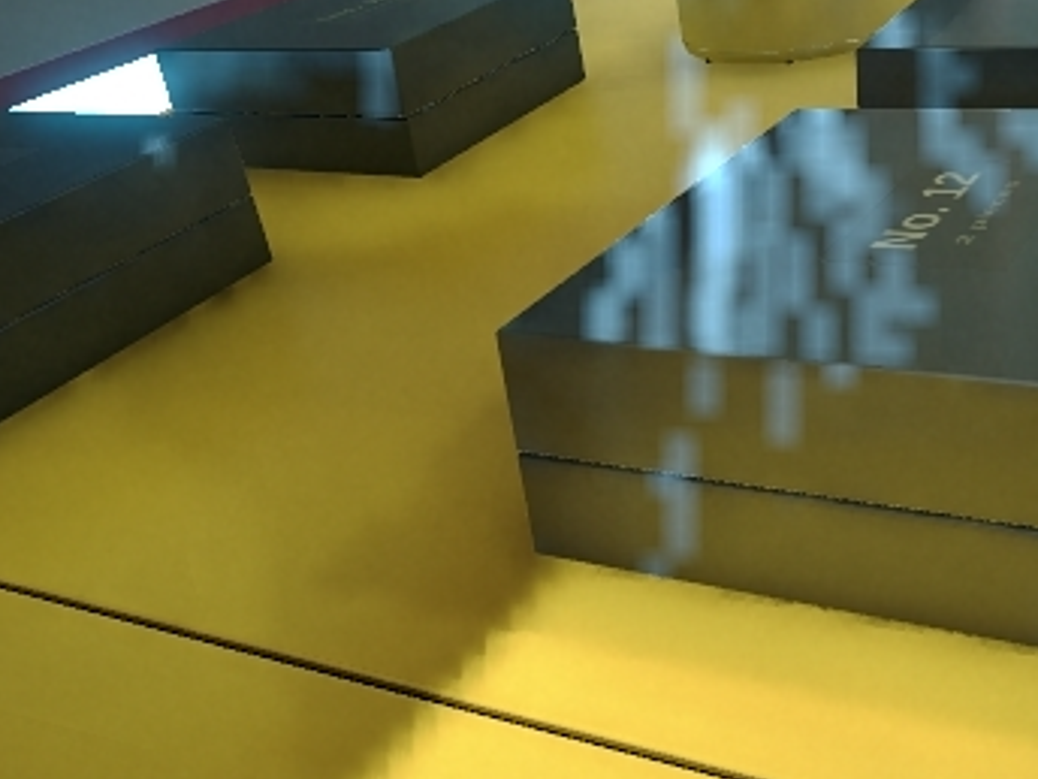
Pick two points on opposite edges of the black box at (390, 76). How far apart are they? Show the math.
Real size ≈ 15.0 cm
Edge pixels: (166, 86), (584, 68)
Apparent size = √((584 − 166)² + (86 − 68)²) = 418 px
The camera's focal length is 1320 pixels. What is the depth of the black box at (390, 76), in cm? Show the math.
Distance from the camera = focal length × real size / apparent size = 1320 × 15.0 / 418 = 47.4 cm
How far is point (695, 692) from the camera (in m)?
0.188
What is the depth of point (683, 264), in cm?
21.9
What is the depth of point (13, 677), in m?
0.215
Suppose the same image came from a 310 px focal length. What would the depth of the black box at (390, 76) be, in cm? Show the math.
Distance from the camera = focal length × real size / apparent size = 310 × 15.0 / 418 = 11.1 cm
